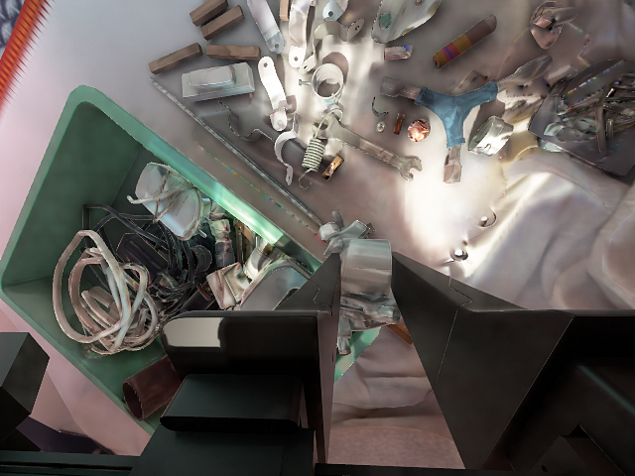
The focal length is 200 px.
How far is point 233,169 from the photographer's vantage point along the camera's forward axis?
0.852ft

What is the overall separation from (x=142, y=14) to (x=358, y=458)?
0.61 metres

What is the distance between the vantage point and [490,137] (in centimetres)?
18.0

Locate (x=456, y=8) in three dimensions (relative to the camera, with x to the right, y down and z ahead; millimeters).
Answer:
(134, -221, 196)

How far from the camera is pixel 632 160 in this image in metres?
0.17

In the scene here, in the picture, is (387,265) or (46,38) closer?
(387,265)

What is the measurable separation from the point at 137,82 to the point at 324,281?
0.37 meters

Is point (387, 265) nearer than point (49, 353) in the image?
Yes

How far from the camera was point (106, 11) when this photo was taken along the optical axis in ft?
0.82

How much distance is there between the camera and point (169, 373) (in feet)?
0.79

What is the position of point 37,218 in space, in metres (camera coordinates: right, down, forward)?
(-0.326, -0.023, 0.237)

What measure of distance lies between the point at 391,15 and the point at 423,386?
1.222 ft

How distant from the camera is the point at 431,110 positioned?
20.4 centimetres

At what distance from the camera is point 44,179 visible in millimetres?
222

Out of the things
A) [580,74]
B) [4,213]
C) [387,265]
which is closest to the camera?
[387,265]

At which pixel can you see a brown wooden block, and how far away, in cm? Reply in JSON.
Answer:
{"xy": [190, 51], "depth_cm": 23.4}

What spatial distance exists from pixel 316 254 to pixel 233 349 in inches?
8.54

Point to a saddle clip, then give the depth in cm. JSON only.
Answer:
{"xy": [279, 147], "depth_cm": 23.8}

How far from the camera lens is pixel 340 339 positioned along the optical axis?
0.311ft
